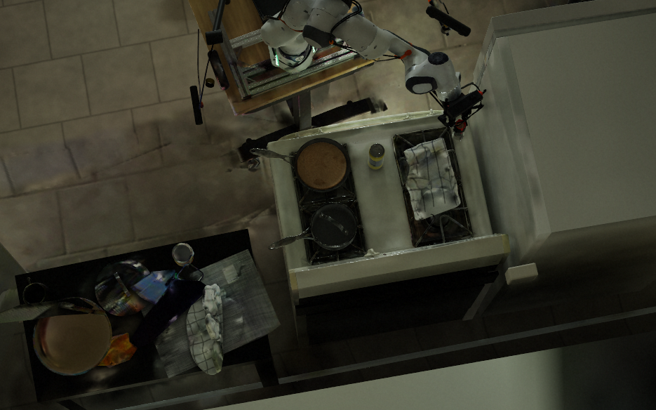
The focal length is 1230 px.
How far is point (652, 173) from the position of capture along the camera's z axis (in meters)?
3.92

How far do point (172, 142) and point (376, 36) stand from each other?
5.456 feet

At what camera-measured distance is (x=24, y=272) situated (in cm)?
517.7

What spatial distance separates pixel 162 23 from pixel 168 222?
951mm

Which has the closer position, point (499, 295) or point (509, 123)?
point (509, 123)

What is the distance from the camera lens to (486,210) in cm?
452.2

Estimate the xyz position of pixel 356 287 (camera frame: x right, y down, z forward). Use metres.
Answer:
(0.099, 0.290, 4.339)

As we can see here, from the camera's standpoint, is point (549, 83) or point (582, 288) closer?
point (549, 83)

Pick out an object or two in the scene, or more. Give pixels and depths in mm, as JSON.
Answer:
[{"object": "saucepan lid", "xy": [339, 222], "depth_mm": 4384}, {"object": "white checked towel", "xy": [441, 196], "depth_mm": 4507}, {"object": "grey placemat", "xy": [244, 326], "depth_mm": 4583}, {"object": "refrigerator", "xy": [526, 26], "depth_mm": 4056}, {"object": "grate", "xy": [466, 206], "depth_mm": 4536}]

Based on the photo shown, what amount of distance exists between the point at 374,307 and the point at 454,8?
1.72m

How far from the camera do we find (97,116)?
5.58m

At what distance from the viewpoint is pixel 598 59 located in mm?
4024

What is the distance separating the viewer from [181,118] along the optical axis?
558.3 cm

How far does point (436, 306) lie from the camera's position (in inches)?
192.94

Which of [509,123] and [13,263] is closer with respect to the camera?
[509,123]

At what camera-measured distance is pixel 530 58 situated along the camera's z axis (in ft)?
13.20

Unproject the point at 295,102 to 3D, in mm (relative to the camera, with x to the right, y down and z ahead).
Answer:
(-137, -424, 5129)

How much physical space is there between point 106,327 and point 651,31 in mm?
2155
